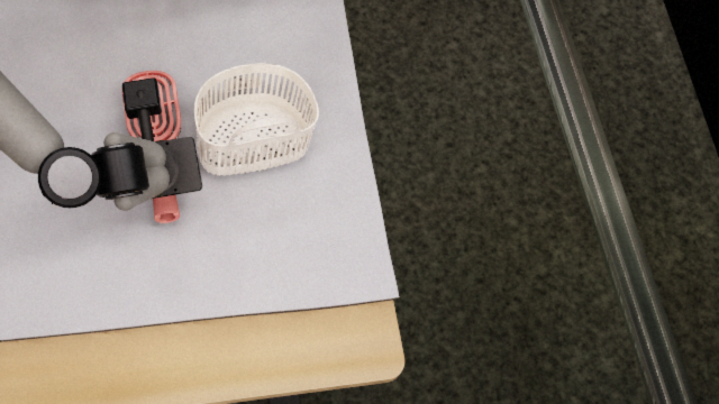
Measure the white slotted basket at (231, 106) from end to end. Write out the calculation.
Physical size ≈ 17.0 cm
Endpoints: (195, 124), (318, 109)
Size in pixels = √((318 - 195)² + (124 - 109)²) = 124 px
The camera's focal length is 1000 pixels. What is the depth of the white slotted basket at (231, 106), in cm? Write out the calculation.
Depth = focal length × physical size / size in pixels = 1000 × 17.0 / 124 = 137.1 cm
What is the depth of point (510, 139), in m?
2.24
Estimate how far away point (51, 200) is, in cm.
103.2
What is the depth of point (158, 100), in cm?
118.9
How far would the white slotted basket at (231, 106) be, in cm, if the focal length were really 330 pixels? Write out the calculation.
Depth = focal length × physical size / size in pixels = 330 × 17.0 / 124 = 45.2 cm
